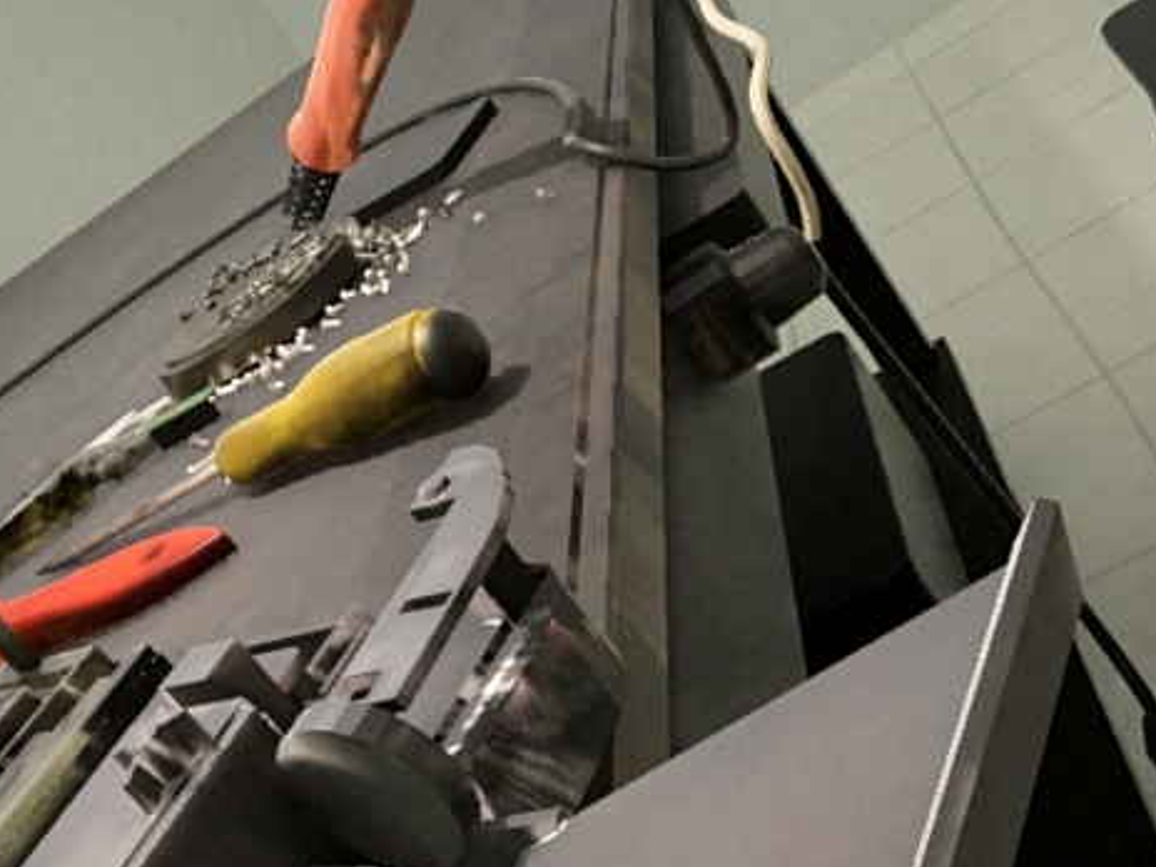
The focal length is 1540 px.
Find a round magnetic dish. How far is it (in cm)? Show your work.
Position in the image: (245, 315)
Edge pixels: (158, 376), (358, 226)
Size in pixels = sqrt((358 - 158)^2 + (376 - 226)^2) = 250 px
Real size: about 10.2 cm
Distance = focal length * real size / size in pixels = 1540 * 10.2 / 250 = 62.8 cm
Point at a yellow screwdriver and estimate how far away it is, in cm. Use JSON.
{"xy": [414, 360], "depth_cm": 41.1}
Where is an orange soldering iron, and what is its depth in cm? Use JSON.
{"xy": [347, 90], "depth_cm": 58.4}
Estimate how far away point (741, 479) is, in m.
0.506
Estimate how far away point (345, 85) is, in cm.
58.1
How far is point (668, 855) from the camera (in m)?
0.166
